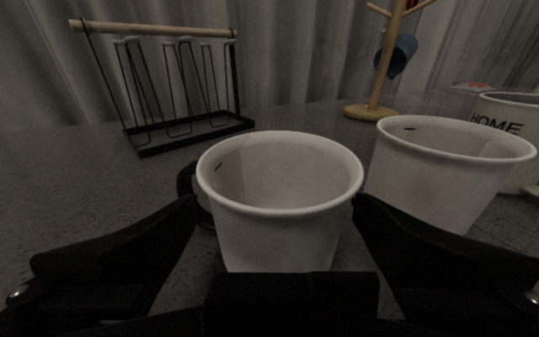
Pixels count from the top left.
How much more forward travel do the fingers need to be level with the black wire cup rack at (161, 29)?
9.9 inches
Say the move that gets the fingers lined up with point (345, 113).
7.1 inches right, 0.4 inches up
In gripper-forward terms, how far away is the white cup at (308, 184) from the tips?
1.6 inches
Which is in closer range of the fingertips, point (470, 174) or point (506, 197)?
point (470, 174)
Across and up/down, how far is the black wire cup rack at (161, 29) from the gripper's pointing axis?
7.0 inches left, 6.1 inches up
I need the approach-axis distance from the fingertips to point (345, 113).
15.7 inches
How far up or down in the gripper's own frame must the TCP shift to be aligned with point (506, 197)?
1.6 inches down
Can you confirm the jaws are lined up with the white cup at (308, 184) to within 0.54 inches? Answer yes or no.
no
